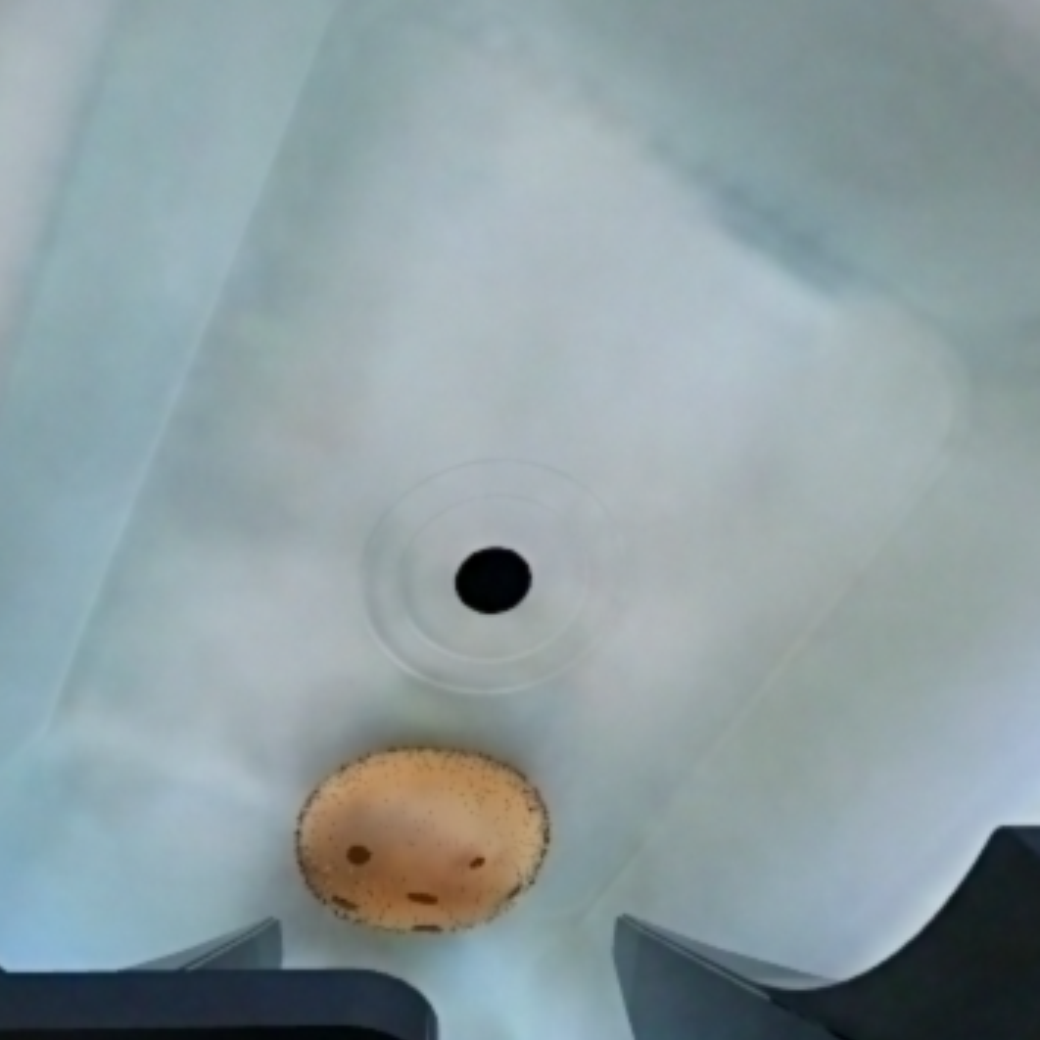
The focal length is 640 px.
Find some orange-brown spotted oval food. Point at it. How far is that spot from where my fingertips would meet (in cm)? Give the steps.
Where the fingertips would meet: pixel (449, 932), depth ≈ 14.1 cm
Orange-brown spotted oval food: pixel (430, 829), depth ≈ 13.6 cm
Ahead = object depth − fingertip depth = 13.6 − 14.1 = -0.5 cm
Right of the fingertips ≈ -0.4 cm
Down from the fingertips ≈ -2.5 cm
Distance = √(ahead² + right² + down²) = √((-0.5)² + (-0.4)² + (-2.5)²) = 2.6 cm
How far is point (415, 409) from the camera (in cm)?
13.6
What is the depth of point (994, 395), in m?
0.135
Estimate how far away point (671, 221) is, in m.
0.125
